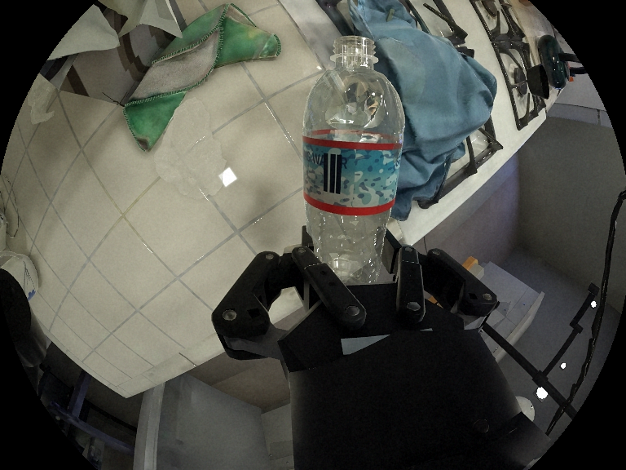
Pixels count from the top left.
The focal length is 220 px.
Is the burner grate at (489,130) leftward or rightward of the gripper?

Right

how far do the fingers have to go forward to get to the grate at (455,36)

178 millimetres

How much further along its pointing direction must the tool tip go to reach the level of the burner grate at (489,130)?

194 millimetres

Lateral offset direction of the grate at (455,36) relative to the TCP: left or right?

Right

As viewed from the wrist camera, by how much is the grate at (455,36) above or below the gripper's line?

Up: 306 millimetres

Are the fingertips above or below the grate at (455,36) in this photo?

Below

